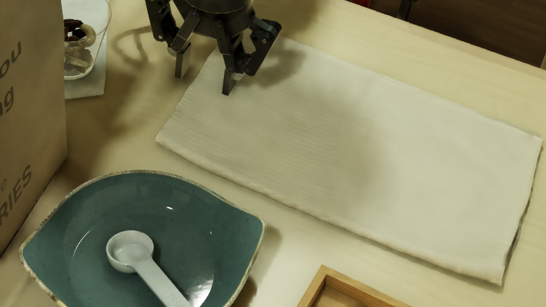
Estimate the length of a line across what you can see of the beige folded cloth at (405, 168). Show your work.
Physical size ≈ 36.4 cm
Opposite edges: (188, 86), (524, 213)
Size in the image = √((524 - 188)² + (213 - 86)²) = 359 px
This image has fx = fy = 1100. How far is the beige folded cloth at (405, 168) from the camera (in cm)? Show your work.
Distance = focal length · physical size / size in the image = 1100 · 36.4 / 359 = 111.5 cm
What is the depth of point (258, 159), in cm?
108.6
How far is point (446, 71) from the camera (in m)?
1.220
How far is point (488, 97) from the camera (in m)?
1.200
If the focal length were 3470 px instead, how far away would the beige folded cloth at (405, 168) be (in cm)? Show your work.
Distance = focal length · physical size / size in the image = 3470 · 36.4 / 359 = 351.8 cm
